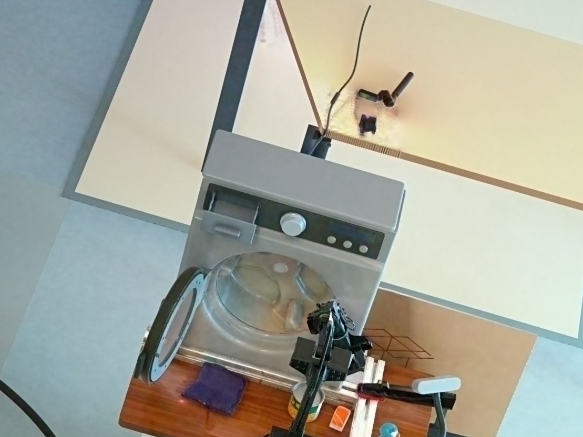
Operator: What's the range from the camera to the dark purple cloth at (x=222, y=389)? I need it in cm.
Robot: Approximately 445 cm.
Operator: Is the washing machine dial at (x=290, y=227) out past 820 cm from the camera? Write 1 for yes and 0 for no.
Robot: 0
Operator: Judging from the image, how far is pixel (x=373, y=199) from the washing machine dial at (x=290, y=227)? I need it in cm.
Robot: Approximately 17 cm.
Operator: Tell me how far into the scene the washing machine door at (x=163, y=333) sits, measured from the camera. I need it in cm.
Robot: Approximately 415 cm.
